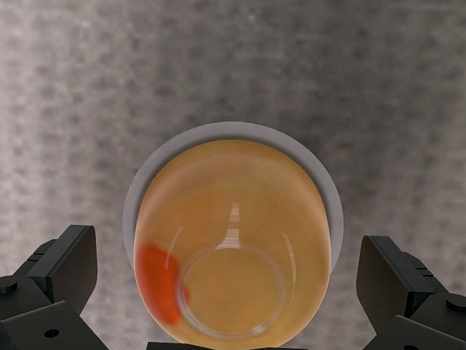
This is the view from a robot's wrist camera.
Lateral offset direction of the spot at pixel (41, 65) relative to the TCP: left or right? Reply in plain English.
To center on the spot at pixel (41, 65), the arm must translate left.
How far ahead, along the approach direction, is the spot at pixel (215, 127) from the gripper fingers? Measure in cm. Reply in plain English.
The forward offset of the spot at pixel (215, 127) from the gripper's fingertips along the approach axis is 3.0 centimetres.
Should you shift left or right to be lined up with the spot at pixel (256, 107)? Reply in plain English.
To center on the spot at pixel (256, 107), the arm must translate right.
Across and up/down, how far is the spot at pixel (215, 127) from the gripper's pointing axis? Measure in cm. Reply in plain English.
The alignment correction needed for the spot at pixel (215, 127) in the end effector's frame is 0.5 centimetres to the left and 3.6 centimetres up.
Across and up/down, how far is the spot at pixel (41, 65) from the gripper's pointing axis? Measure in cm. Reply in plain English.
The sideways and vertical offset from the gripper's axis to the spot at pixel (41, 65) is 6.9 centimetres to the left and 5.9 centimetres up.
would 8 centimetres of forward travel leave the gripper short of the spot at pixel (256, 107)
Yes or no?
No
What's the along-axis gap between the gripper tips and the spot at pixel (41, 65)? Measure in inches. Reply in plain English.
The forward offset of the spot at pixel (41, 65) from the gripper's fingertips along the approach axis is 1.3 inches.
